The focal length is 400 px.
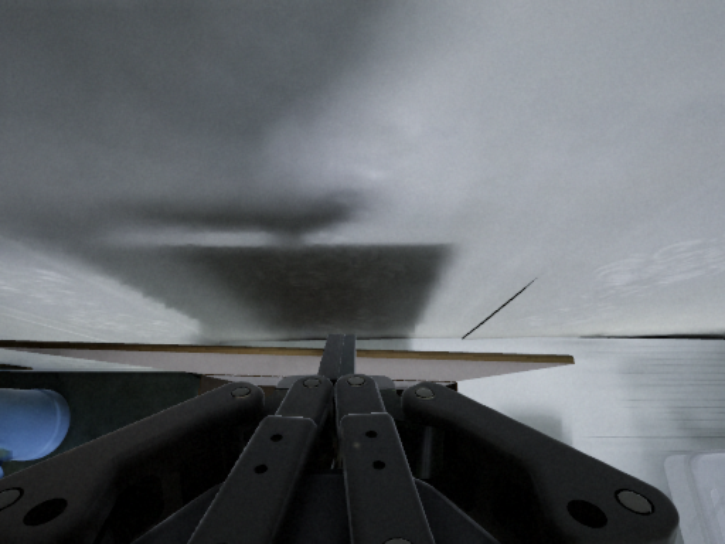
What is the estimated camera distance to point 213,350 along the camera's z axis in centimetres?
17.7

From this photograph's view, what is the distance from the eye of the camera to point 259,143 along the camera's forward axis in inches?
6.42

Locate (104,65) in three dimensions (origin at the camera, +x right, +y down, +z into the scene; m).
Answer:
(-0.081, -0.065, 0.126)

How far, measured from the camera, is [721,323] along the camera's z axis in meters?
0.543

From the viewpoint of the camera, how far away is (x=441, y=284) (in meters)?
0.348

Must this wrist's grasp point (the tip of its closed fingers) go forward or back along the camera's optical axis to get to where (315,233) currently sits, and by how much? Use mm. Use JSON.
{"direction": "forward", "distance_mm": 88}

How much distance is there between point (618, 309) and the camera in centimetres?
44.6

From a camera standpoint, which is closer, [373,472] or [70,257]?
[373,472]

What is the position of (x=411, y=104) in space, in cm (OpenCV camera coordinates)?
(1.8, -6.0, 14.3)

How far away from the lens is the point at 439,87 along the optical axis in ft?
0.447

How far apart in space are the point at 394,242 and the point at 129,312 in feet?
1.061

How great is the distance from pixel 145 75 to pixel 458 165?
12.5cm

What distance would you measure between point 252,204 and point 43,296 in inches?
11.50

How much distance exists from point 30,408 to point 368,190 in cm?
108.6

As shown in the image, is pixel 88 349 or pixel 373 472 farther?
pixel 88 349

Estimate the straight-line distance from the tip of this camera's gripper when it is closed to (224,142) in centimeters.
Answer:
9.9

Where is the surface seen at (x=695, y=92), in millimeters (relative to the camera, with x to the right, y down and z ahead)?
(117, -63, 140)

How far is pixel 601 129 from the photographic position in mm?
158

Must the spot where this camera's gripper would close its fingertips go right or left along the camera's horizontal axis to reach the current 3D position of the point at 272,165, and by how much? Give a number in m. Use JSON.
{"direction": "left", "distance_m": 0.032}

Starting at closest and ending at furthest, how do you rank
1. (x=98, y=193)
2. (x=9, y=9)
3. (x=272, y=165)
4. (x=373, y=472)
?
(x=373, y=472) < (x=9, y=9) < (x=272, y=165) < (x=98, y=193)

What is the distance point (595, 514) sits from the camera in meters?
0.069

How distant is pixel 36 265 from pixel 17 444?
2.817 ft

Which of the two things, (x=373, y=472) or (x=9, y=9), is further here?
(x=9, y=9)

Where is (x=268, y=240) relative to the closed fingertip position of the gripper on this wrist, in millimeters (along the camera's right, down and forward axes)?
(-52, -54, 97)

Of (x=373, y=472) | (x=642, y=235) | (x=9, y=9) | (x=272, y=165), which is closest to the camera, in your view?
(x=373, y=472)

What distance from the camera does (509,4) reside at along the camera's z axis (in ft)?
0.357

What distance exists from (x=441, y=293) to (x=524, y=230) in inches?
5.58
